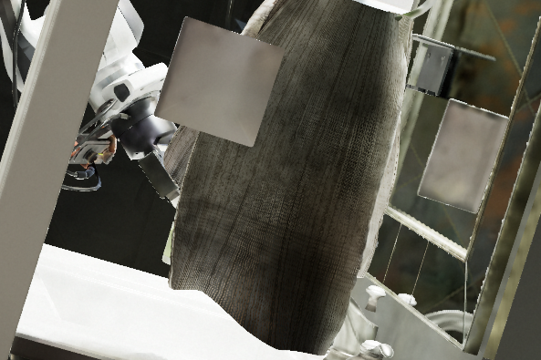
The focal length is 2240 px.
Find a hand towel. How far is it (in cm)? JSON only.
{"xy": [326, 133], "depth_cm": 255.7}
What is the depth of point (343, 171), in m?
2.559
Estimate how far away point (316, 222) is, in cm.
256.3
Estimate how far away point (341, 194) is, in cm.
256.1
